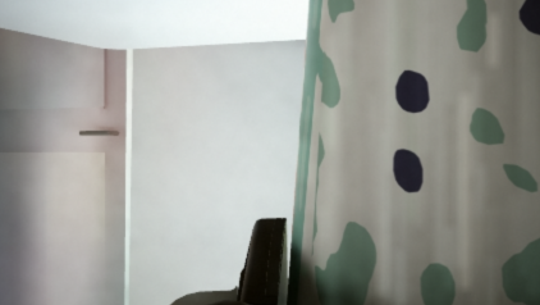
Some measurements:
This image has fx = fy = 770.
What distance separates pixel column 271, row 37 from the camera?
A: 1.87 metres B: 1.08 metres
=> A
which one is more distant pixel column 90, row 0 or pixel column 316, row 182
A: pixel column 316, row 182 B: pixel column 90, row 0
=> B
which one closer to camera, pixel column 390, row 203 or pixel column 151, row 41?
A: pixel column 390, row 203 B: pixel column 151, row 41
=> A
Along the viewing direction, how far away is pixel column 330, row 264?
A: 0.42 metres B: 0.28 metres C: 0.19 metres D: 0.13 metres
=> D
